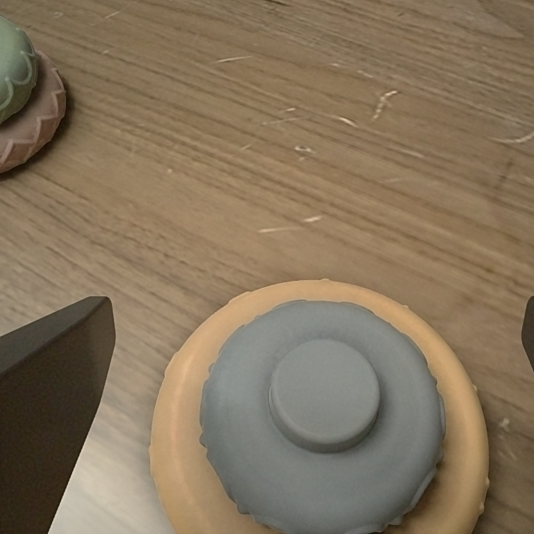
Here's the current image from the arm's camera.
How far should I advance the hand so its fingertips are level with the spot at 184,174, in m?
That'd be 0.120 meters.
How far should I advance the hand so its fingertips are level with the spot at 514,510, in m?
That'd be 0.018 meters.
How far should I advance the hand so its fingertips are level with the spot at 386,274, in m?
That'd be 0.082 meters.
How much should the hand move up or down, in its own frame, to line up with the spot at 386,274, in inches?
The up/down move of the end effector in its own frame that lines it up with the spot at 386,274 is 1.0 inches down.
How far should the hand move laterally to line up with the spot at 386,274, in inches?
Estimate: 1.2 inches to the right.
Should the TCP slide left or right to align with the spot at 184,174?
Hmm, left.
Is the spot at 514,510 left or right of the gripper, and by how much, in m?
0.059 meters to the right to line up with the spot at 514,510.
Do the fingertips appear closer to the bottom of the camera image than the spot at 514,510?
No.
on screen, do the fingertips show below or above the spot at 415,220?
The fingertips appear below the spot at 415,220 in the image.
